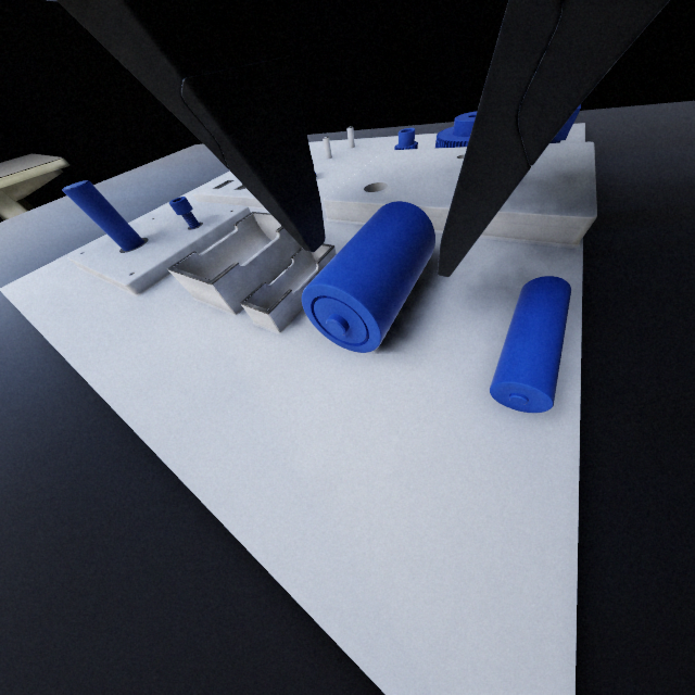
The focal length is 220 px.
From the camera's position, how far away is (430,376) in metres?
0.078

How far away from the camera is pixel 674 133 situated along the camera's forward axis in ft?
0.579

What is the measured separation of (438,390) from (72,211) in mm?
570

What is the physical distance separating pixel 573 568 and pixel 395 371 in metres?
0.060

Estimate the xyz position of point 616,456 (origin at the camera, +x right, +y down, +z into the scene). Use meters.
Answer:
(0.076, 0.031, 0.062)

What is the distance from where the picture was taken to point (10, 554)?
71 mm

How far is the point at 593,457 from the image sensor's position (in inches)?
2.47

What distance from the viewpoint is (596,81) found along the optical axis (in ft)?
0.085

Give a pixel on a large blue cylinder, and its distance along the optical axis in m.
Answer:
(351, 302), 0.065 m

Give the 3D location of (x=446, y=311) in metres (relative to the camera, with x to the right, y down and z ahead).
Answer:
(0.043, -0.016, 0.095)

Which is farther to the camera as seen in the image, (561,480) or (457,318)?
(457,318)

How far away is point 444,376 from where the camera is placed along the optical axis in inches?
3.05

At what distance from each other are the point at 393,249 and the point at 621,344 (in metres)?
0.092

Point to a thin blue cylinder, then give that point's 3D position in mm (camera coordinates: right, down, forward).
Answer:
[531, 354], at (52, 2, 62)

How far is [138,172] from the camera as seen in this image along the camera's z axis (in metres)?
0.446

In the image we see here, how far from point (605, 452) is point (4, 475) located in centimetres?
21.6

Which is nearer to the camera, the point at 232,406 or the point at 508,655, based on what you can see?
the point at 508,655

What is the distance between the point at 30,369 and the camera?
0.411 feet

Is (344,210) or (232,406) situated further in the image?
(344,210)
